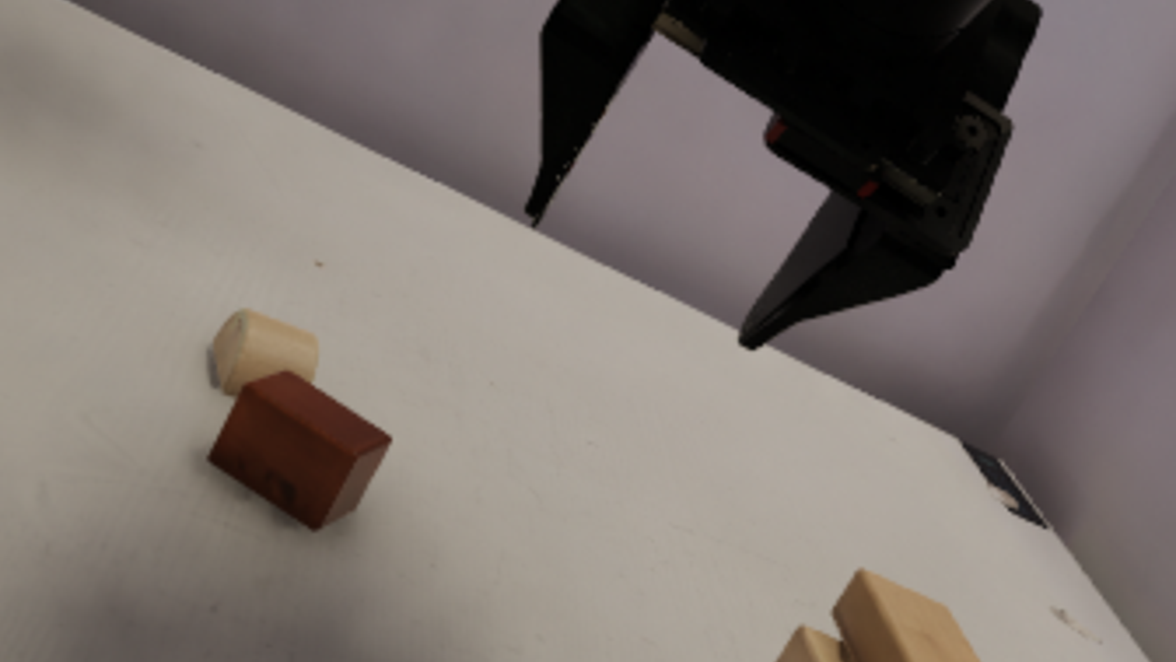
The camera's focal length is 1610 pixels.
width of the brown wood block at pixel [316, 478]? Roughly 5.1 centimeters
